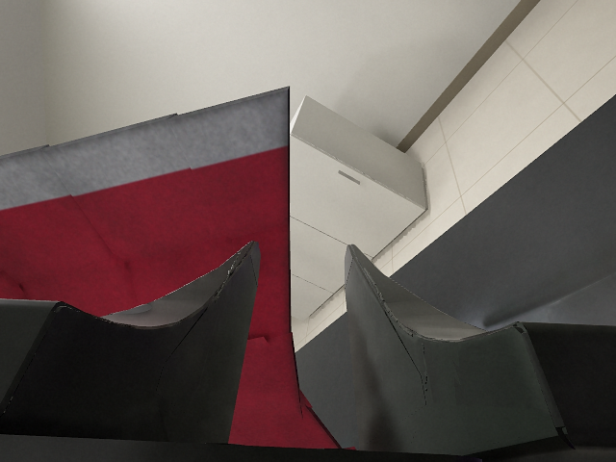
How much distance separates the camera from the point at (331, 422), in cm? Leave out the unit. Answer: 66.0
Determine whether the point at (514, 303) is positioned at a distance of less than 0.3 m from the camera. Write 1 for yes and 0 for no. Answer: 0
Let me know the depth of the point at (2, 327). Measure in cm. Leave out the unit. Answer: 3.3
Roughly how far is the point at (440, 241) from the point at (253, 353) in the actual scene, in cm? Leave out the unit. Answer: 45.8
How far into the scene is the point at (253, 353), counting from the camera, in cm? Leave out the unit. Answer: 23.2
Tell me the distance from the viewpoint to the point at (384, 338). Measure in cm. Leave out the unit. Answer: 8.3
